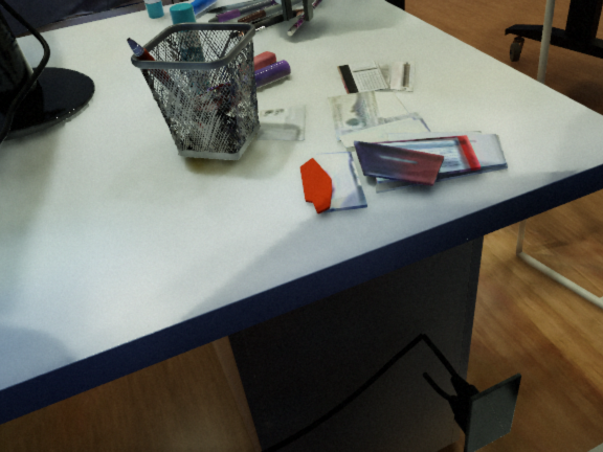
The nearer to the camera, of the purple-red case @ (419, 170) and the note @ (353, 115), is the purple-red case.
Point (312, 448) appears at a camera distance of 34.4 inches.
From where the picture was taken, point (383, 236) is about 18.1 inches away.
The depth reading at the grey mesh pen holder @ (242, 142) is 22.7 inches.
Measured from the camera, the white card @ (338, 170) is 21.1 inches away.
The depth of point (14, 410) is 15.7 inches.
